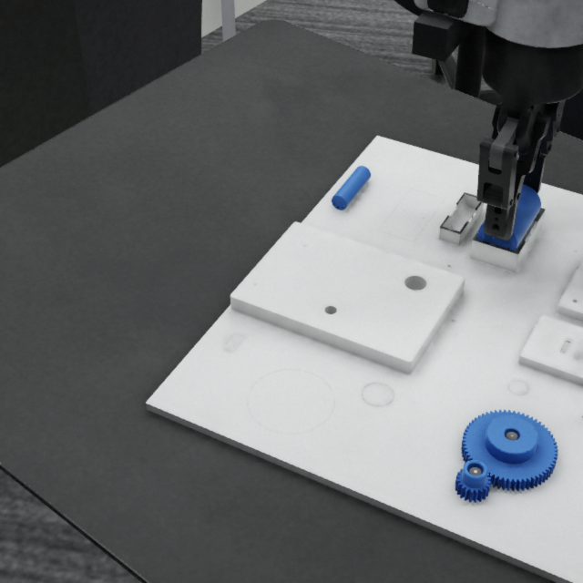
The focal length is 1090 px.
Any idea how far the point at (93, 241) is from the small blue gear at (472, 486)? Roughly is fine.
It comes to 39 centimeters.

From the camera's point of view, which is nearer: the thin long blue cylinder at (363, 177) or the large blue gear at (531, 466)?
the large blue gear

the point at (98, 370) or the small blue gear at (472, 486) nearer to camera
That's the small blue gear at (472, 486).

camera distance: the point at (480, 120) less than the point at (39, 474)?
no

